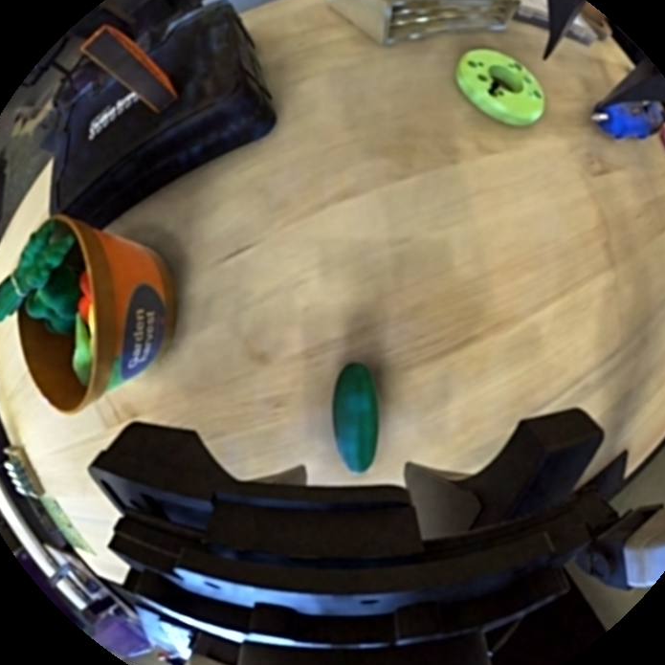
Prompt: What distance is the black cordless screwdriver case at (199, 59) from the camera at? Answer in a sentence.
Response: Looking through the camera, the black cordless screwdriver case at (199, 59) is about 120 mm away.

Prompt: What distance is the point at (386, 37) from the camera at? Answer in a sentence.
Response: In this image, the depth of the point at (386, 37) is roughly 151 mm.

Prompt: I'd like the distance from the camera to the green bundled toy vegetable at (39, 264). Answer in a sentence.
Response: From the look of it, the green bundled toy vegetable at (39, 264) is 107 mm from the camera.

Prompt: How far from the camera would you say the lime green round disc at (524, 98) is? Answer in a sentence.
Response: The lime green round disc at (524, 98) lies at roughly 141 mm from the camera.

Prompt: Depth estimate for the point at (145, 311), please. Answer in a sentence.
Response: The point at (145, 311) has a depth from the camera of 164 mm.

